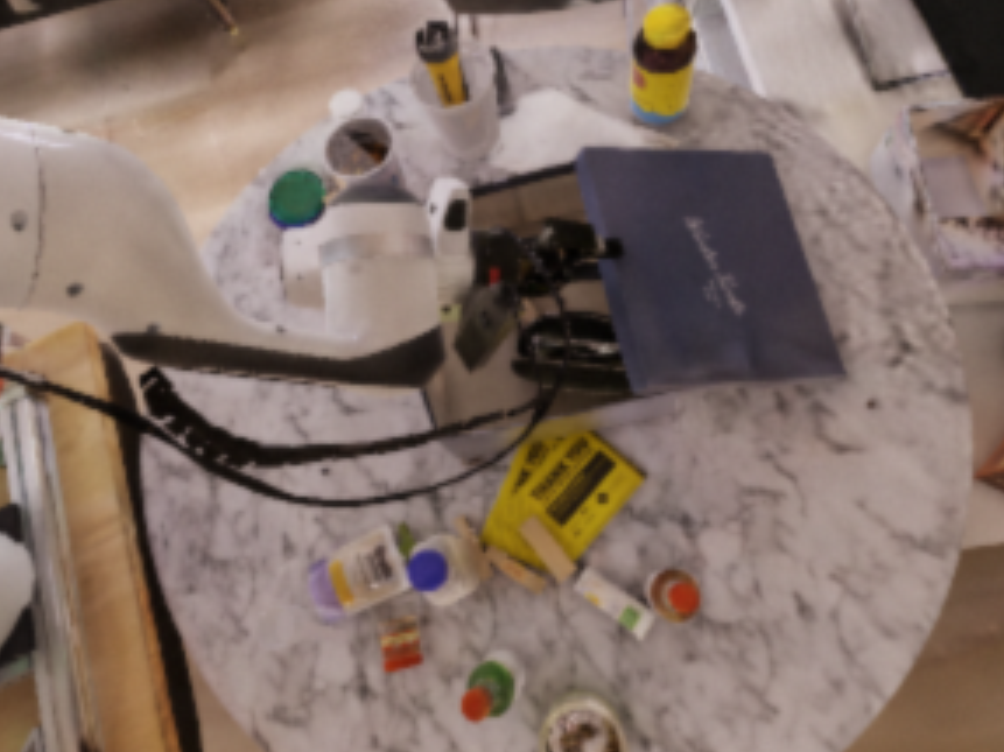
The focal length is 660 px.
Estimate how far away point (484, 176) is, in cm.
97.2
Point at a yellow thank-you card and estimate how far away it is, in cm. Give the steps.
Pixel: (589, 463)
Opposite edges: (545, 526), (615, 448)
Apparent size = sqrt((615 - 545)**2 + (526 - 448)**2) = 105 px
True size ~ 12.3 cm
Distance = focal length * true size / apparent size = 660 * 12.3 / 105 = 77.3 cm
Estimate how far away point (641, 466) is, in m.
0.795
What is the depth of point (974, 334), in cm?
92.3
